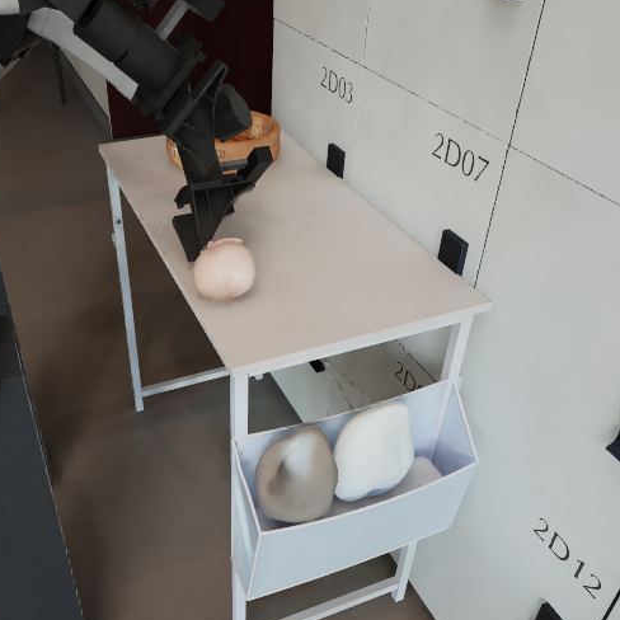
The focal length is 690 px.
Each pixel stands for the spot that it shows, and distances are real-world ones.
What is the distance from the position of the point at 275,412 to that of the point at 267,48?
148.9 cm

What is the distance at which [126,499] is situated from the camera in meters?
1.607

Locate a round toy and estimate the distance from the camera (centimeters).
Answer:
(225, 261), 93.6 centimeters

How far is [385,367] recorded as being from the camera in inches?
53.42

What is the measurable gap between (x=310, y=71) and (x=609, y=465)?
0.906 meters

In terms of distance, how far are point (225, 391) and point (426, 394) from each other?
3.138 ft

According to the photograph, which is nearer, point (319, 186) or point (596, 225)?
point (596, 225)

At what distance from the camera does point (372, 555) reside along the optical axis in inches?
44.50

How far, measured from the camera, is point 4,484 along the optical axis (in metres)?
0.909

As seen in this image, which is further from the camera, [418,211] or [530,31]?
[418,211]

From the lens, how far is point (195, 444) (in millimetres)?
1773

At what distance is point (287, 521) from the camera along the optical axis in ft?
3.175

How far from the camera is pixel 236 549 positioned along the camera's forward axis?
3.452 feet

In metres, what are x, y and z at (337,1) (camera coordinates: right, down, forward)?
(0.045, -0.540, 1.238)

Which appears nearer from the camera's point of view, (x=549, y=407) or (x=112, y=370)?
(x=549, y=407)

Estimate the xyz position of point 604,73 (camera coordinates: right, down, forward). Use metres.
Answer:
(0.313, -0.254, 0.783)

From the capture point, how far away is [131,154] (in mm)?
1404

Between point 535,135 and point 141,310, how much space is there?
1.611 meters
